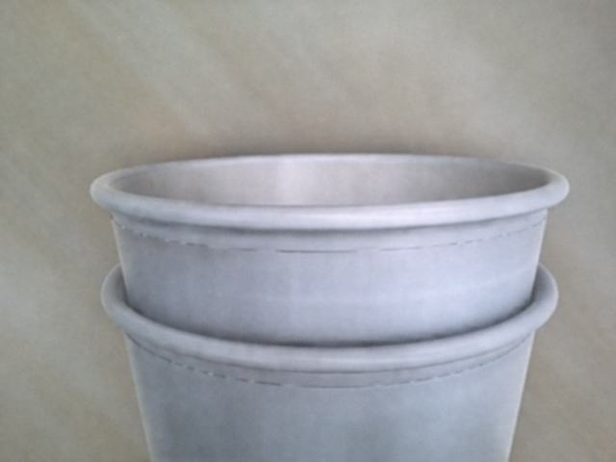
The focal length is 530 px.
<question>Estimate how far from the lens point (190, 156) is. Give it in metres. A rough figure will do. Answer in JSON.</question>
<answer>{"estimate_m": 0.15}</answer>
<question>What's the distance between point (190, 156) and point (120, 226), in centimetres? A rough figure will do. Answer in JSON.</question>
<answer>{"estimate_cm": 7}</answer>
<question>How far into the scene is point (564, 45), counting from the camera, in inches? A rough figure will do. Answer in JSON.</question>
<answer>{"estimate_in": 6}</answer>
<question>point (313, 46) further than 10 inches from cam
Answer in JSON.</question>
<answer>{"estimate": false}</answer>
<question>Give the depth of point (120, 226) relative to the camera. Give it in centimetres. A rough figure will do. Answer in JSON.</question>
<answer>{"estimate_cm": 9}</answer>
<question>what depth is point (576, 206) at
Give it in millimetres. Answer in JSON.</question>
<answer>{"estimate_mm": 152}</answer>
